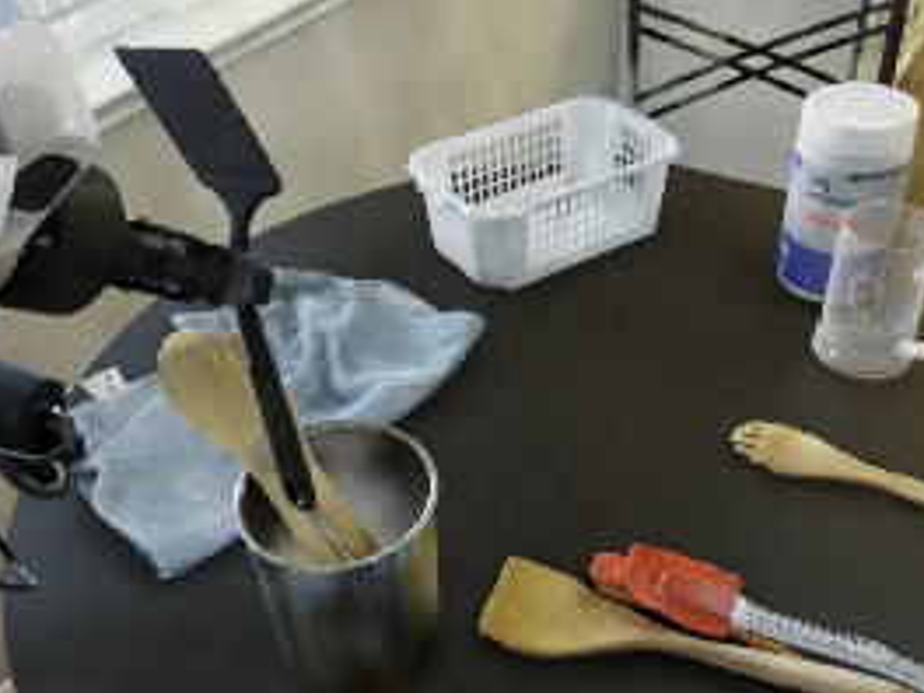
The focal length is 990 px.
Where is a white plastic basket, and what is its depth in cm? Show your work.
Position in the image: (484, 229)
Edge pixels: (430, 230), (678, 148)
Apparent size = √((678 - 430)² + (230 - 148)²) = 261 px
Real size ≈ 30.3 cm
Depth = focal length × real size / apparent size = 990 × 30.3 / 261 = 114.9 cm
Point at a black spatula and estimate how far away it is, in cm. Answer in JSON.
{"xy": [243, 180], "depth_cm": 55.1}
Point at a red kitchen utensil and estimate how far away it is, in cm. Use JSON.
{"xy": [687, 600], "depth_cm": 74.9}
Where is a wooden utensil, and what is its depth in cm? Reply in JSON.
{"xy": [764, 453], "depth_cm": 89.7}
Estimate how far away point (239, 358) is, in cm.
73.1
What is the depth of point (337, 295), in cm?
114.0
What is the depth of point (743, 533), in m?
0.835
